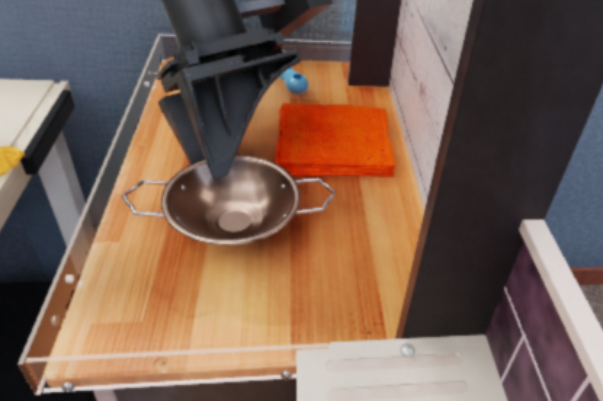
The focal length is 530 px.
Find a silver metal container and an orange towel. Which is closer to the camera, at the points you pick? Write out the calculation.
Silver metal container: at (202, 205), depth ~ 42.0 cm
Orange towel: at (316, 134), depth ~ 50.8 cm
Comparison: 42.0 < 50.8
Closer: silver metal container
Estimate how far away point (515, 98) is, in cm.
22.0
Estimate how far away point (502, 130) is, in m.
0.230
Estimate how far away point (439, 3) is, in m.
0.413
